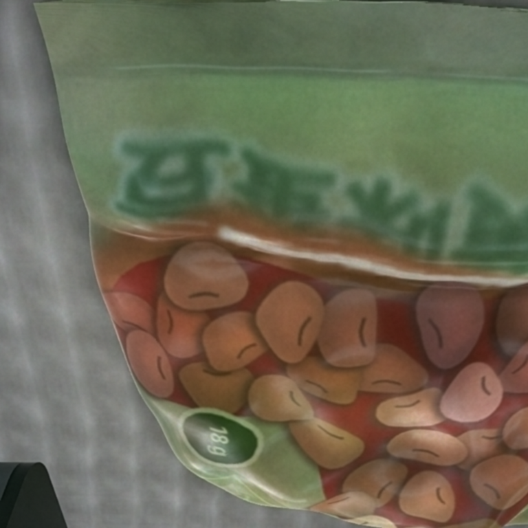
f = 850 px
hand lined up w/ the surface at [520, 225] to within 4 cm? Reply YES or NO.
YES
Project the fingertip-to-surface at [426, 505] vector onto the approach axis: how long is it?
0.9 cm
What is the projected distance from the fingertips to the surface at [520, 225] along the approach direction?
1.4 cm
